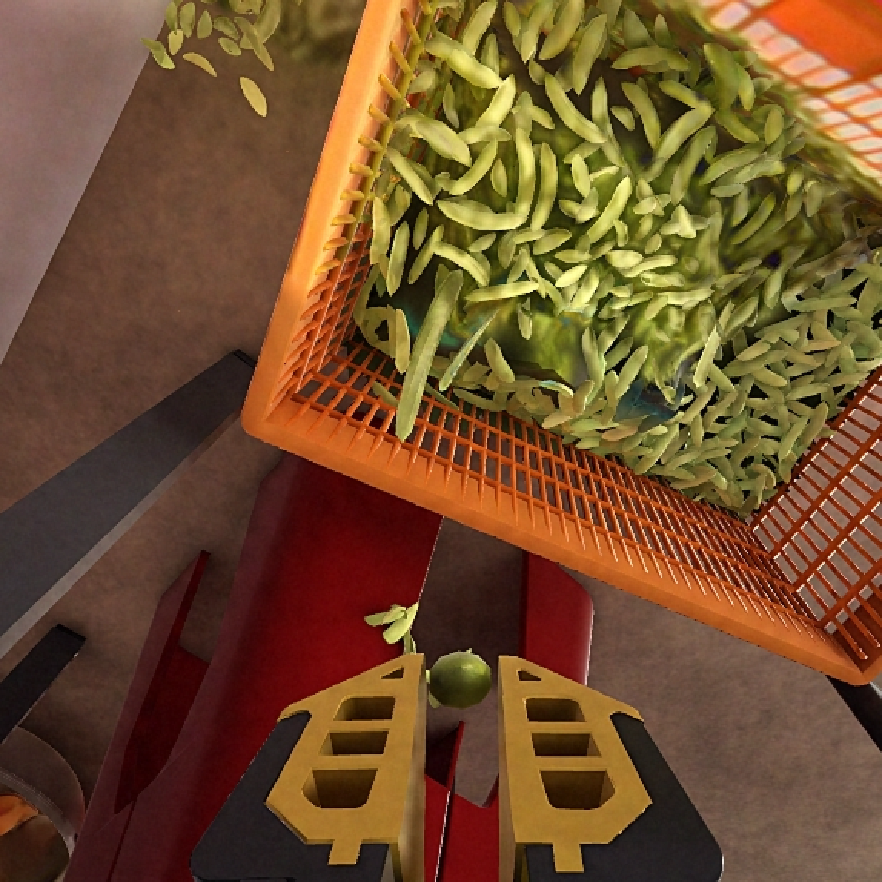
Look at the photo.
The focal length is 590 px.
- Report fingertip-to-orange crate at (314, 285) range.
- Roughly 27.7 centimetres
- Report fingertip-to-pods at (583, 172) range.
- Roughly 34.9 centimetres
